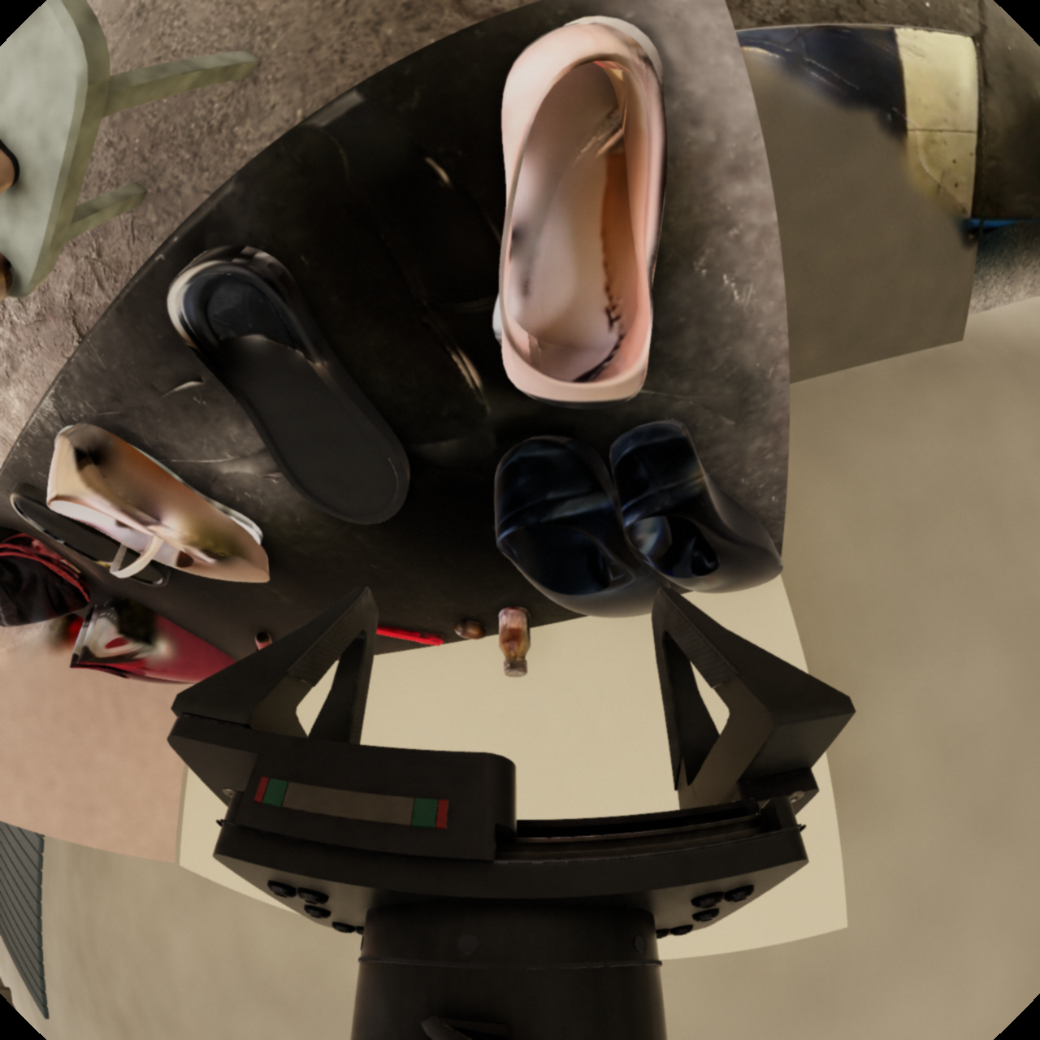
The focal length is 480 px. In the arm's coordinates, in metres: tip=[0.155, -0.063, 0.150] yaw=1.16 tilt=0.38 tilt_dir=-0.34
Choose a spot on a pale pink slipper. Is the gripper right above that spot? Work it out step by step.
Pale pink slipper: pixel (578, 185)
Going straight down, the gripper lands at: (507, 353)
Offset right in the picture ~ 0.034 m
Offset up in the picture ~ 0.082 m
Picture right, in the arm's axes = (cos(yaw), sin(yaw)) = (cos(1.16), sin(1.16)) = (0.399, 0.917)
Picture up, in the arm's axes = (-sin(yaw), cos(yaw)) = (-0.917, 0.399)
Move = offset right * picture right + offset up * picture up = 0.034 * (0.399, 0.917) + 0.082 * (-0.917, 0.399) = (-0.062, 0.064) m
New position = tip + move = (0.155, -0.063) + (-0.062, 0.064) = (0.093, 0.001) m
Length of the move = sqrt((-0.062)**2 + 0.064**2) = 0.089 m
Lined up (within 0.02 m)? 0.089 >= 0.02, so no
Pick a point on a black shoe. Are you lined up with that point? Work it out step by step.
Black shoe: pixel (652, 502)
Going straight down, the gripper lands at: (507, 353)
Offset right in the picture ~ 0.090 m
Offset up in the picture ~ -0.098 m
Picture right, in the arm's axes = (cos(yaw), sin(yaw)) = (cos(1.16), sin(1.16)) = (0.399, 0.917)
Picture up, in the arm's axes = (-sin(yaw), cos(yaw)) = (-0.917, 0.399)
Move = offset right * picture right + offset up * picture up = 0.090 * (0.399, 0.917) + (-0.098) * (-0.917, 0.399) = (0.126, 0.043) m
New position = tip + move = (0.155, -0.063) + (0.126, 0.043) = (0.281, -0.020) m
Length of the move = sqrt(0.126**2 + 0.043**2) = 0.133 m
Lined up (within 0.02 m)? 0.133 >= 0.02, so no
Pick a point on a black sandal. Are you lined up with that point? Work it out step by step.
Black sandal: pixel (317, 455)
Going straight down, the gripper lands at: (507, 353)
Offset right in the picture ~ -0.140 m
Offset up in the picture ~ -0.095 m
Picture right, in the arm's axes = (cos(yaw), sin(yaw)) = (cos(1.16), sin(1.16)) = (0.399, 0.917)
Picture up, in the arm's axes = (-sin(yaw), cos(yaw)) = (-0.917, 0.399)
Move = offset right * picture right + offset up * picture up = -0.140 * (0.399, 0.917) + (-0.095) * (-0.917, 0.399) = (0.031, -0.166) m
New position = tip + move = (0.155, -0.063) + (0.031, -0.166) = (0.186, -0.229) m
Length of the move = sqrt(0.031**2 + (-0.166)**2) = 0.169 m
Lined up (within 0.02 m)? 0.169 >= 0.02, so no
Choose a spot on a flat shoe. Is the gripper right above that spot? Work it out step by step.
Flat shoe: pixel (177, 526)
Going straight down, the gripper lands at: (507, 353)
Offset right in the picture ~ -0.278 m
Offset up in the picture ~ -0.129 m
Picture right, in the arm's axes = (cos(yaw), sin(yaw)) = (cos(1.16), sin(1.16)) = (0.399, 0.917)
Picture up, in the arm's axes = (-sin(yaw), cos(yaw)) = (-0.917, 0.399)
Move = offset right * picture right + offset up * picture up = -0.278 * (0.399, 0.917) + (-0.129) * (-0.917, 0.399) = (0.007, -0.306) m
New position = tip + move = (0.155, -0.063) + (0.007, -0.306) = (0.162, -0.369) m
Length of the move = sqrt(0.007**2 + (-0.306)**2) = 0.306 m
Lined up (within 0.02 m)? 0.306 >= 0.02, so no
